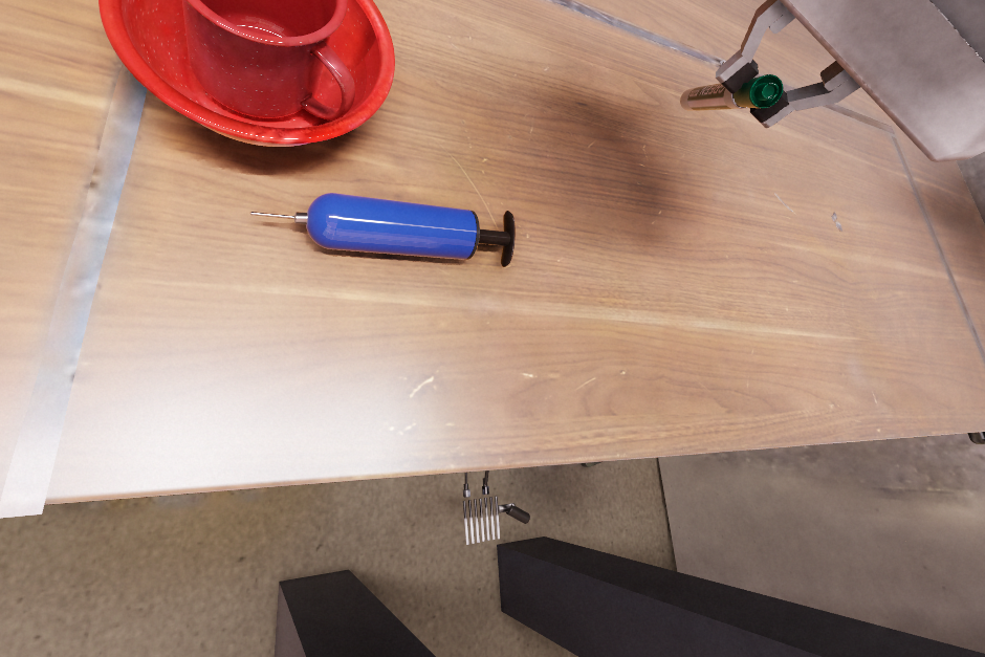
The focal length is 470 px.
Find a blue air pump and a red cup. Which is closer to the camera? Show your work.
Blue air pump: at (427, 222), depth: about 31.2 cm
Red cup: at (242, 41), depth: about 25.6 cm
Comparison: 25.6 < 31.2
Closer to the camera: red cup
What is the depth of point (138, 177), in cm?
28.0
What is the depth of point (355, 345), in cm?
30.2
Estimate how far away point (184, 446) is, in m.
0.248
